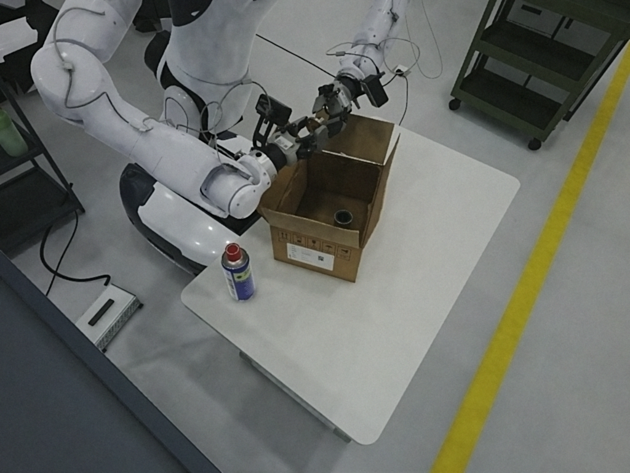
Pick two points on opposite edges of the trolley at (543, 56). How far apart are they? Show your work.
Real size: about 65.1 cm
Endpoints: (479, 24), (590, 80)
Size in the image = sqrt((590 - 479)^2 + (80 - 24)^2) = 124 px
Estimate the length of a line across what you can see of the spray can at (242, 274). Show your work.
Real size: about 6.4 cm
Endpoints: (225, 278), (252, 272)
Size in the image = sqrt((252 - 225)^2 + (278 - 272)^2) = 28 px
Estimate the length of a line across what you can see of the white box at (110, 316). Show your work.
Real size: about 14.7 cm
Endpoints: (94, 301), (121, 326)
Size in the image = sqrt((121 - 94)^2 + (326 - 301)^2) = 37 px
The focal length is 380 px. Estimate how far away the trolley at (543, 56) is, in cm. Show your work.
Distance = focal length * real size / size in the image = 380 * 65.1 / 124 = 199.5 cm
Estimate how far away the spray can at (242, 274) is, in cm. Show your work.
Distance = focal length * real size / size in the image = 380 * 6.4 / 28 = 86.9 cm
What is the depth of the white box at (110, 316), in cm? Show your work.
Distance = focal length * real size / size in the image = 380 * 14.7 / 37 = 151.0 cm
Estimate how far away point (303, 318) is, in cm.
96.2
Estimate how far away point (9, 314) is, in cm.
43.7
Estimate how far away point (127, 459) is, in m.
0.362
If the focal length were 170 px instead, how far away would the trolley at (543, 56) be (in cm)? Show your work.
Distance = focal length * real size / size in the image = 170 * 65.1 / 124 = 89.2 cm
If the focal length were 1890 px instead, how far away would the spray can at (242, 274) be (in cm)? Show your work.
Distance = focal length * real size / size in the image = 1890 * 6.4 / 28 = 432.0 cm
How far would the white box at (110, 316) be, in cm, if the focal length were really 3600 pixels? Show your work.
Distance = focal length * real size / size in the image = 3600 * 14.7 / 37 = 1430.3 cm
